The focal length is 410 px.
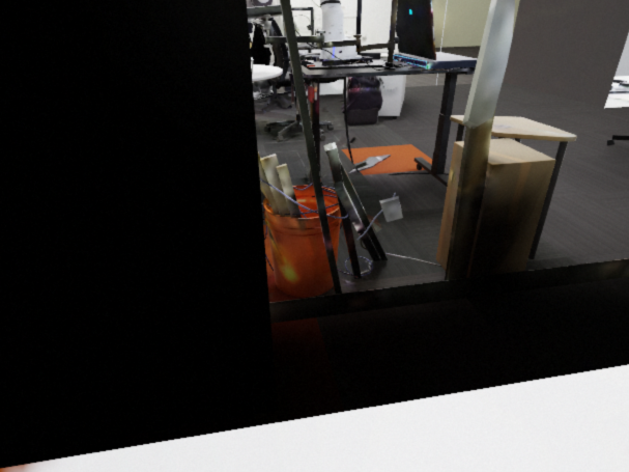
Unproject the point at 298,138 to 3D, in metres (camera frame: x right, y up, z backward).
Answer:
(-0.142, 0.876, -3.684)

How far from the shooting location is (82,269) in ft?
2.83

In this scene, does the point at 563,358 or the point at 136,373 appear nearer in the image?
the point at 136,373

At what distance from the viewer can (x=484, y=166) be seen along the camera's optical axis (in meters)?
1.41

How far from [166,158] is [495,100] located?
3.330ft

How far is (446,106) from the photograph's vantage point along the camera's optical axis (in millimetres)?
2436

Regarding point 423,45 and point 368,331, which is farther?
point 423,45

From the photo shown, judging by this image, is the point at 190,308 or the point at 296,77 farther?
the point at 296,77

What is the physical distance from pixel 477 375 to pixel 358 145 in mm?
2475

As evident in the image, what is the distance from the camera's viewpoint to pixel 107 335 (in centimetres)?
95.6

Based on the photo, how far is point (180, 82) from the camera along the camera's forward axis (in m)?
0.73

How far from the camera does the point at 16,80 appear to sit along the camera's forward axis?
0.68 m

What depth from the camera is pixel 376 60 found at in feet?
7.62

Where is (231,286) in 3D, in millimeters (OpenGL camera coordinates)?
(-195, -119, -958)

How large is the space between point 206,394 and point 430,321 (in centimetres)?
84.3

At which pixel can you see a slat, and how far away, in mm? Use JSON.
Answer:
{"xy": [268, 168], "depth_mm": 1383}

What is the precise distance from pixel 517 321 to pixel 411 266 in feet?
1.58

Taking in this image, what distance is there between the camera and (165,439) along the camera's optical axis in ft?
3.65
